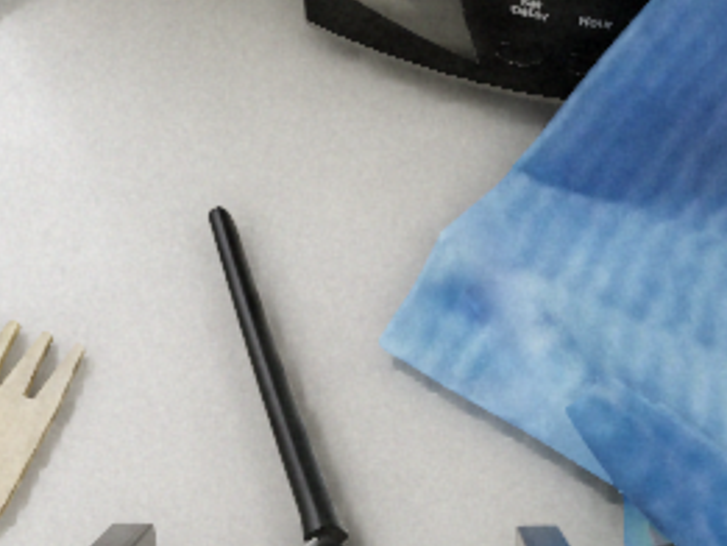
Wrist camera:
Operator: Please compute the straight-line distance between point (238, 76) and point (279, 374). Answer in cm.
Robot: Roughly 8.6 centimetres
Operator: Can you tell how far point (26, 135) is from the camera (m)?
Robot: Roughly 0.254 metres
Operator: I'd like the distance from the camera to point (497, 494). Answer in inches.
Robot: Roughly 8.2 inches
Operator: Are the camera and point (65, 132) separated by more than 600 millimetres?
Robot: No
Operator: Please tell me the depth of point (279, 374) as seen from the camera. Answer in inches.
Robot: Roughly 8.2 inches
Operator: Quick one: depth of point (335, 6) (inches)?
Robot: Roughly 10.0 inches
